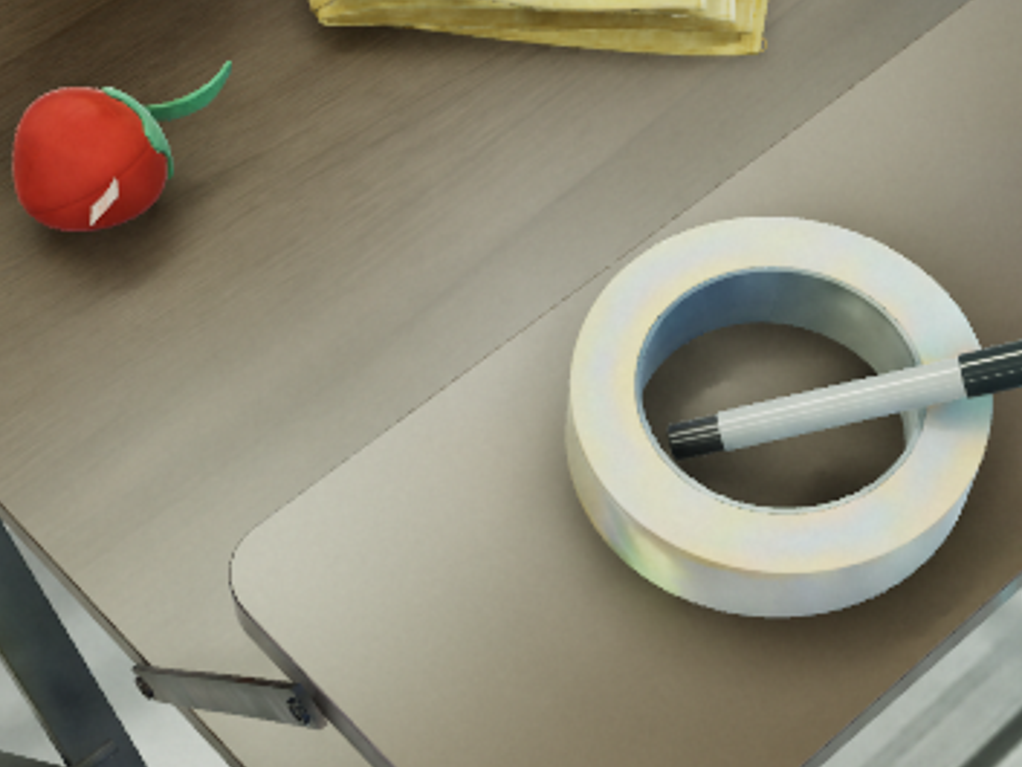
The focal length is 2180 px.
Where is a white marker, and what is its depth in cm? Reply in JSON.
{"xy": [774, 421], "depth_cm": 57.5}
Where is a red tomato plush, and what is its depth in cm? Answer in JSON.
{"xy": [120, 178], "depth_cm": 75.6}
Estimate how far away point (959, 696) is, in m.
1.49
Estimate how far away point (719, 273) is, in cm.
59.4
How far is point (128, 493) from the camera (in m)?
0.73
